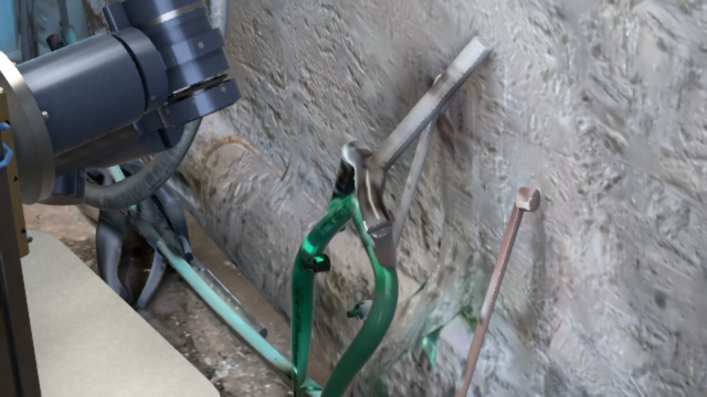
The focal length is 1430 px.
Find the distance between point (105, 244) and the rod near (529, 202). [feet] 2.8
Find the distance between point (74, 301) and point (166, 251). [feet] 2.0
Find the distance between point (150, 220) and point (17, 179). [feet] 3.0
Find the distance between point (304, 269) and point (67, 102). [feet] 1.8
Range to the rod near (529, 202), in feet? 5.5
